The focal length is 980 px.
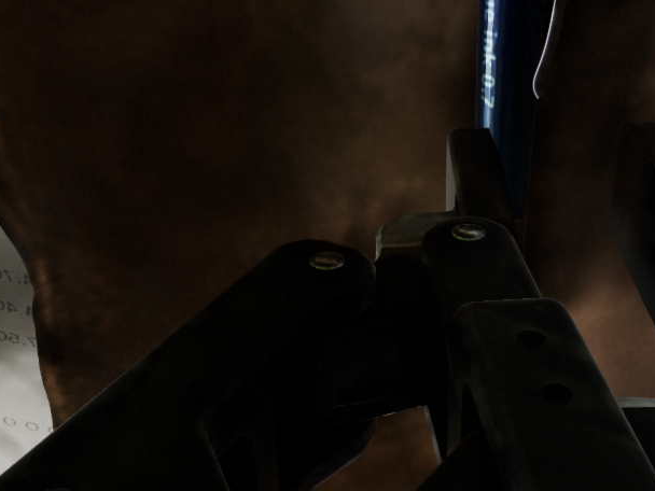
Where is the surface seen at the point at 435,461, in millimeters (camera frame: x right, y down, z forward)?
(25, 49, 223)

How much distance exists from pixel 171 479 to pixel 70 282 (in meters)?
0.11

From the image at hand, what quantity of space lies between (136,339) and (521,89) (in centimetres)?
9.1

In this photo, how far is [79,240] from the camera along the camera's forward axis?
188mm

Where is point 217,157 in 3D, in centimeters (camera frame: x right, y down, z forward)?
(-2.2, -1.7, 19.5)

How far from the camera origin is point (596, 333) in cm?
20.4

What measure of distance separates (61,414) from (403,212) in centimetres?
8.1

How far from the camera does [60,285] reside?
191 millimetres

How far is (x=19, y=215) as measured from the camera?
0.608 feet

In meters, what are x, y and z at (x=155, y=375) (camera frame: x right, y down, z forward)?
(-0.017, 0.013, 0.101)

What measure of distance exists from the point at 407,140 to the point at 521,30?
33mm

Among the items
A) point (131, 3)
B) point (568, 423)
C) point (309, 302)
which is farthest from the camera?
point (131, 3)

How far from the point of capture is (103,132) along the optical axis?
186mm

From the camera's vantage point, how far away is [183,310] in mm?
202

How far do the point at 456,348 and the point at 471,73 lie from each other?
0.10 m

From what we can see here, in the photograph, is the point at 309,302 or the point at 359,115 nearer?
the point at 309,302

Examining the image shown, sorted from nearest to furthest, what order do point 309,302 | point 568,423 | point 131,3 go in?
point 568,423 → point 309,302 → point 131,3

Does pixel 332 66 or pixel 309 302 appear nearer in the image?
pixel 309 302

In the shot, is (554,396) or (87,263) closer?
(554,396)

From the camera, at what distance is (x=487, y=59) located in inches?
6.96

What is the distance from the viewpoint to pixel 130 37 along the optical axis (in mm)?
184

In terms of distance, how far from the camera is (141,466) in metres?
0.09
